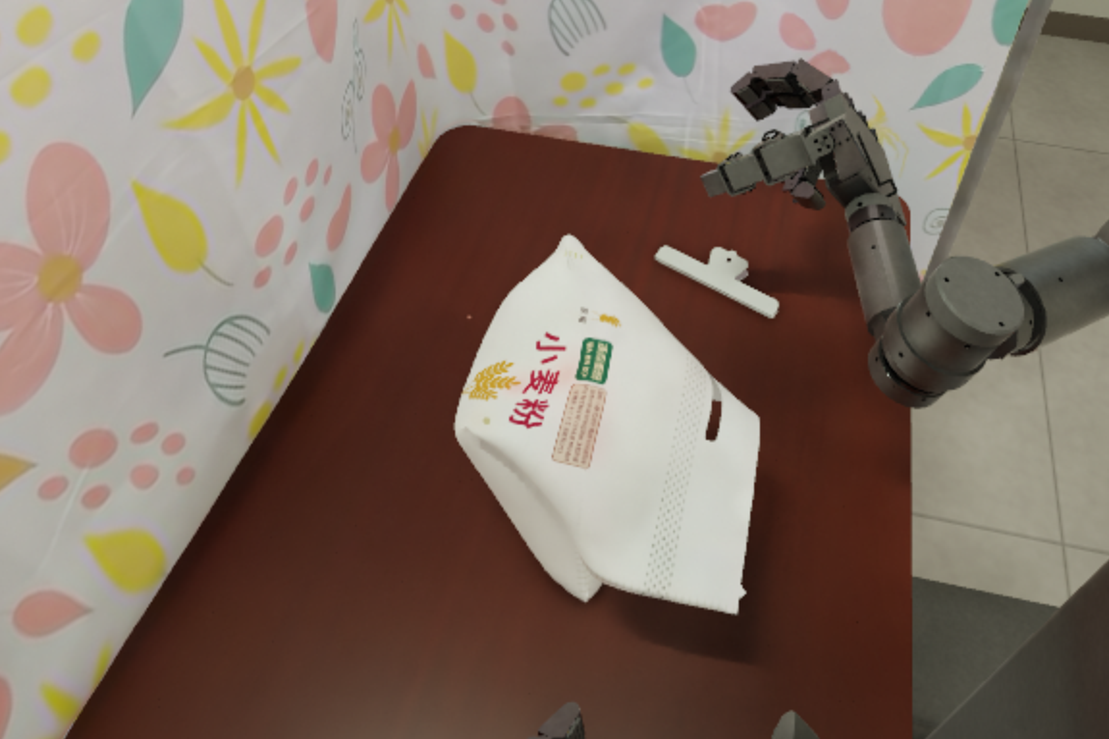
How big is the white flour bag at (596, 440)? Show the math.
Real size ≈ 26.9 cm
Endpoints: (487, 332), (740, 581)
Apparent size = sqrt((740 - 487)^2 + (581 - 332)^2) = 355 px
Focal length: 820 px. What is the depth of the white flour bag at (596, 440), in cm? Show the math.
Distance = focal length * real size / apparent size = 820 * 26.9 / 355 = 62.1 cm
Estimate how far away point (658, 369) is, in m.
0.63
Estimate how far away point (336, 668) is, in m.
0.63
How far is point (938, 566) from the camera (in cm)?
146.3
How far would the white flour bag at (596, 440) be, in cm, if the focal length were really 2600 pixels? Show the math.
Distance = focal length * real size / apparent size = 2600 * 26.9 / 355 = 197.0 cm
